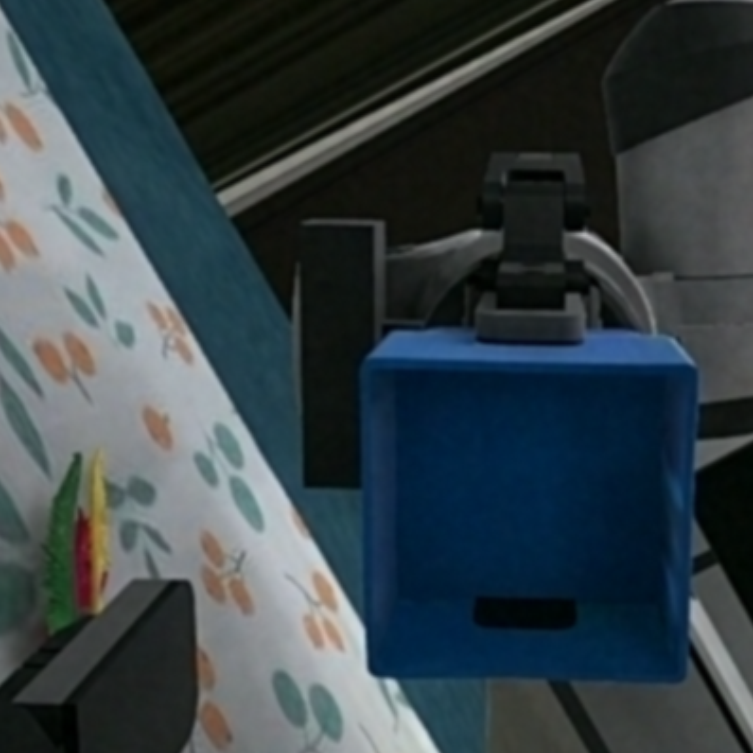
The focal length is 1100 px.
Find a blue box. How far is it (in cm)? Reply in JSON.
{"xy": [453, 449], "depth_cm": 23.7}
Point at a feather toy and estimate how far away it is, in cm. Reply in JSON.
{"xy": [69, 564], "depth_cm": 38.4}
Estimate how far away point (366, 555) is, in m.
0.20
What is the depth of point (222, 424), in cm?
64.3
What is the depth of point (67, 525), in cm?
39.6
